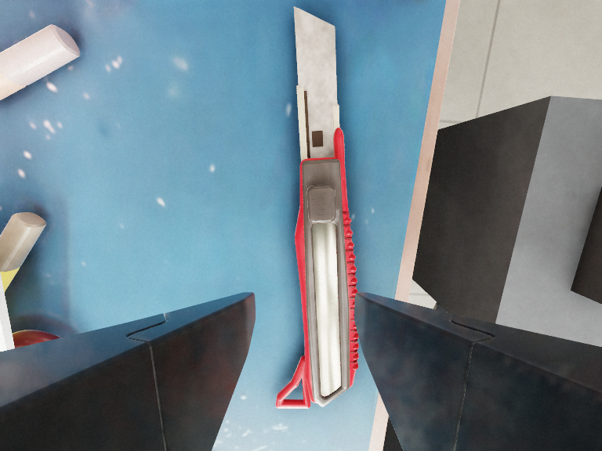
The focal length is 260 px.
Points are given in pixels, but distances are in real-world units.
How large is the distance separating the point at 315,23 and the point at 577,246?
0.578 ft

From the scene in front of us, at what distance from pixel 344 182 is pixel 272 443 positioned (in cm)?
16.7

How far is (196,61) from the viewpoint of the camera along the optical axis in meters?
0.12

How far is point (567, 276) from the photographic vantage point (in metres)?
0.14

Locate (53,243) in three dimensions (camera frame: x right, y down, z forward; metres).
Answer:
(-0.128, 0.010, 0.133)

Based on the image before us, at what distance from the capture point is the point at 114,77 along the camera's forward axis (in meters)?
0.12

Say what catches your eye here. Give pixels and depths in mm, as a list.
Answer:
- red utility knife (327, 185): 112 mm

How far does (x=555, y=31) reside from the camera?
0.78 m

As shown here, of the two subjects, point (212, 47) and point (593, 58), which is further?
point (593, 58)

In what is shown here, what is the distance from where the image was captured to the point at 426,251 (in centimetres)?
23.1

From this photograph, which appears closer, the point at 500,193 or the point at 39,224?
the point at 39,224

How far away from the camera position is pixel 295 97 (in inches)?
4.74

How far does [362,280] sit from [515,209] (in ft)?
0.30

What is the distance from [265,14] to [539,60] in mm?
1097

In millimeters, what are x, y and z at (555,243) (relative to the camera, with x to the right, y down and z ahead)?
(138, 10, 139)

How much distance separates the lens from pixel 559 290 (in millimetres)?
145

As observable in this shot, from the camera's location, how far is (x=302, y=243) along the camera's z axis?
0.402 ft

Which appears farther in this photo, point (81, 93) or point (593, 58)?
point (593, 58)
